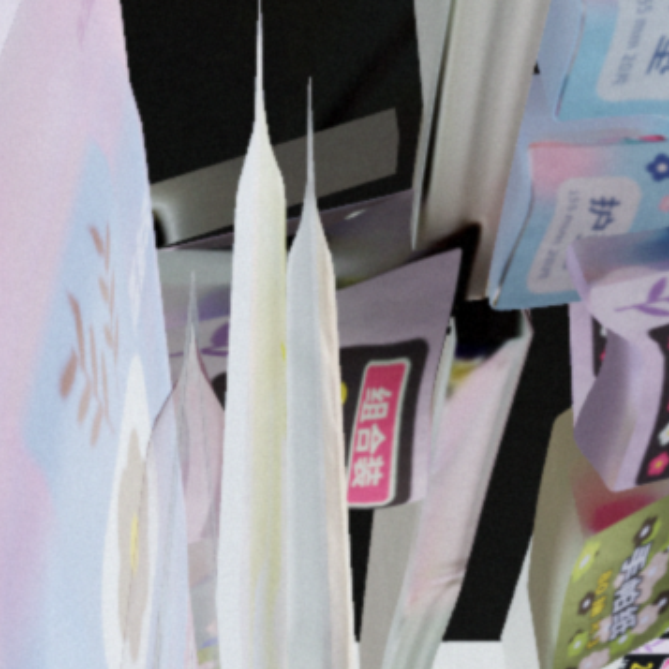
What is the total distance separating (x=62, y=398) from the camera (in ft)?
0.62

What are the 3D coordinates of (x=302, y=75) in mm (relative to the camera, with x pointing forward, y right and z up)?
(1000, -30, 231)

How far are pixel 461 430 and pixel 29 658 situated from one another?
572 mm

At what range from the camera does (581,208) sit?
61.7 cm

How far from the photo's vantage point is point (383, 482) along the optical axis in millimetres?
755

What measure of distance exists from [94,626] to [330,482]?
0.188 feet

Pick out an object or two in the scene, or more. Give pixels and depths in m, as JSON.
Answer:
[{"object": "small pad pack", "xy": [606, 32], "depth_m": 0.541}, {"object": "cream packet", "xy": [308, 463], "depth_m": 0.215}]

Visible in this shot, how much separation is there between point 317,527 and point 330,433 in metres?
0.03

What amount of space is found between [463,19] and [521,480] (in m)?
1.00

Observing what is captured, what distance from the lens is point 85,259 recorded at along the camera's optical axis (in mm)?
217

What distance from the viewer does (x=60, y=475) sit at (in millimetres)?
186

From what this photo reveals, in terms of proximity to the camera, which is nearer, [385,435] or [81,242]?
[81,242]

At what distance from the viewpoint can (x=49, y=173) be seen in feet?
0.68

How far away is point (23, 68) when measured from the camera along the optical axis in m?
0.19

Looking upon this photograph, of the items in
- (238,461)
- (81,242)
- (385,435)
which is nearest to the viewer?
(238,461)

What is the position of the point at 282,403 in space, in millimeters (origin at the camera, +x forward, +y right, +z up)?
(224, -11, -15)

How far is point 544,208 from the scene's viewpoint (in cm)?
61.4
